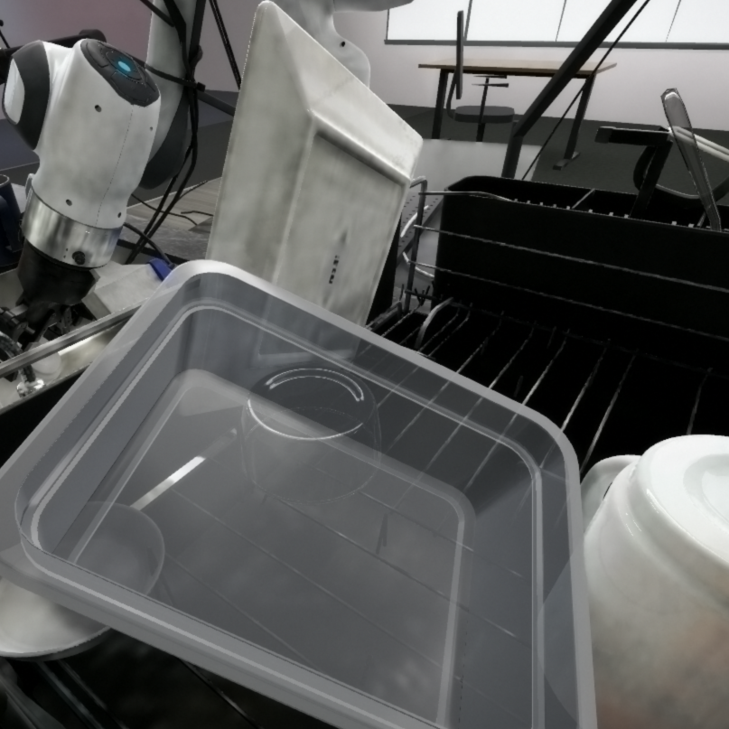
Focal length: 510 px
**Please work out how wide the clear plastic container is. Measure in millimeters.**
175 millimetres

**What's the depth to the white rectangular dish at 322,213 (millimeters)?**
265 millimetres

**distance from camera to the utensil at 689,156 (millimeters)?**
318 millimetres

